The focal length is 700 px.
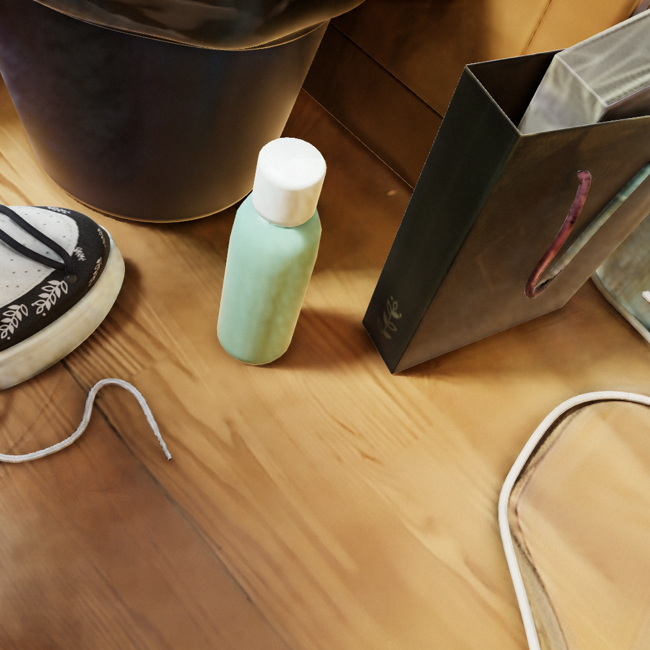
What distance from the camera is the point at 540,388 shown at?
0.504m

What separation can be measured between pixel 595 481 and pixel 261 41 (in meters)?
0.348

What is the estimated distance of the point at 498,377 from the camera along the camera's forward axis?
50.1cm

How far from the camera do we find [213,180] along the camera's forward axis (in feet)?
1.585

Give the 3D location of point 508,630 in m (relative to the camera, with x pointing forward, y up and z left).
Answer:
(0.403, -0.176, -0.106)

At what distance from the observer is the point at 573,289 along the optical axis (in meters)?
0.524

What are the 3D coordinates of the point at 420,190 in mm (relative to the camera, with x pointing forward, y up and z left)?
(389, 75, -53)

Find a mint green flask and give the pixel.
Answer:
(290, 225)

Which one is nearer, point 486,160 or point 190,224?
point 486,160

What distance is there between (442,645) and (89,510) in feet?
0.693

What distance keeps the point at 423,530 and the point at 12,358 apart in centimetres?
26.5

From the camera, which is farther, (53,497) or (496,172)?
(53,497)

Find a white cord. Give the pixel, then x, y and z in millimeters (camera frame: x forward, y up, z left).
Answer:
(89,398), at (423, -45, 143)

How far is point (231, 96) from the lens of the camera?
0.411 meters

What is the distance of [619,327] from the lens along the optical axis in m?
0.553

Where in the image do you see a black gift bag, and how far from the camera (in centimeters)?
[492, 263], 40.6 centimeters

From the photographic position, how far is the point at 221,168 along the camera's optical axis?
474 mm

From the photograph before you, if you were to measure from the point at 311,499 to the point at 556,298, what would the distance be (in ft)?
0.790

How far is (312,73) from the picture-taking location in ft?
1.993

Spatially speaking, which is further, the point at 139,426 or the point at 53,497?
the point at 139,426
